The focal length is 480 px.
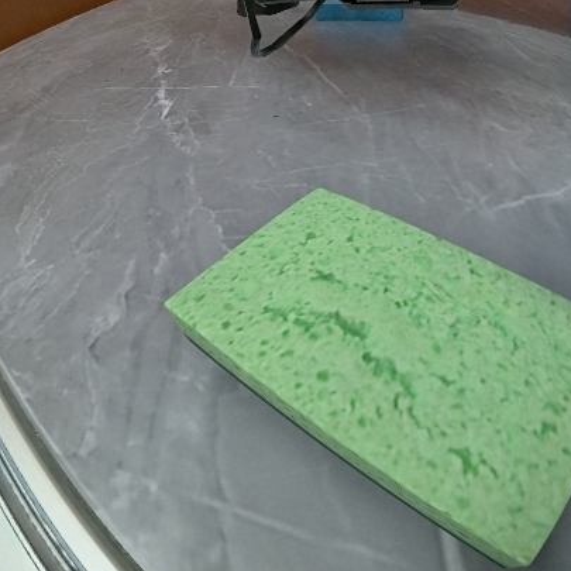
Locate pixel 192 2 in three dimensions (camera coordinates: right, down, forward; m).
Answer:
(-0.118, -0.334, 0.491)

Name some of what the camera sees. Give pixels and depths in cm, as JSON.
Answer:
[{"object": "green cleaning sponge", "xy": [396, 365], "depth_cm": 11.1}]

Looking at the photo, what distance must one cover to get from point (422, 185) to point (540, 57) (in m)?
0.197

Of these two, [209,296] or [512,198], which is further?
[512,198]

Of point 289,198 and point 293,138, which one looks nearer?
point 289,198

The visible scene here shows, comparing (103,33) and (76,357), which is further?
(103,33)

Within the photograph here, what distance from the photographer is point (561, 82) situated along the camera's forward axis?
24.9cm

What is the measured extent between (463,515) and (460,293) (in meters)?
0.061

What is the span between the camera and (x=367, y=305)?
0.125m

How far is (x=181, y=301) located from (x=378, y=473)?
2.85 inches

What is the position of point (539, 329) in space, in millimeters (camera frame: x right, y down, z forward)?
(65, 12, 111)

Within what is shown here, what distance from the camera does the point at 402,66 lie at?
0.912 feet

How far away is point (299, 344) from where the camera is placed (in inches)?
4.67

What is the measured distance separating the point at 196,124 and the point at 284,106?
0.050 metres

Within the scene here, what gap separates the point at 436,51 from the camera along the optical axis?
11.58 inches

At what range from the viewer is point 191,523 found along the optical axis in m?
0.109

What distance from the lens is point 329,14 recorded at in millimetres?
360

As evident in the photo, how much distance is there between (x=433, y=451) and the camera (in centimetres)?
9.5
